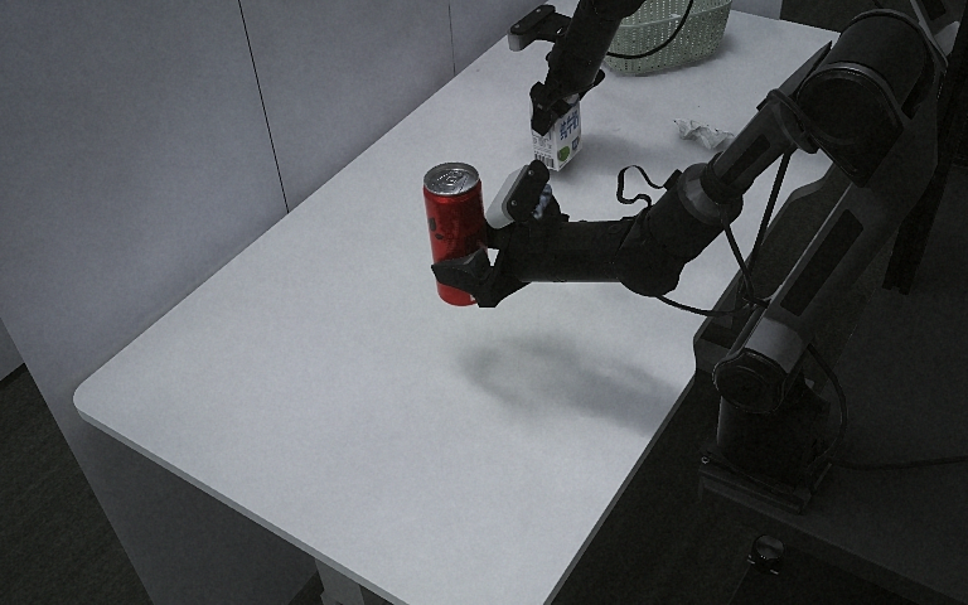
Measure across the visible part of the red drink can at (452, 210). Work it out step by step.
Actual size ≈ 5.6 cm
Edges: (426, 214), (483, 206)
Size in the image = √((483 − 426)² + (214 − 206)²) = 58 px
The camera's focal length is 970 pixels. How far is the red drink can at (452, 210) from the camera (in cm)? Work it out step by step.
Depth = focal length × actual size ÷ size in the image = 970 × 5.6 ÷ 58 = 93.7 cm
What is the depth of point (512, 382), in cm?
107.8
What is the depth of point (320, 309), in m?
1.183
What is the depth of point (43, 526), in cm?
188.6
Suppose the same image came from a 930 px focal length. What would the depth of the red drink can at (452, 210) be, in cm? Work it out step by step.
Depth = focal length × actual size ÷ size in the image = 930 × 5.6 ÷ 58 = 89.8 cm
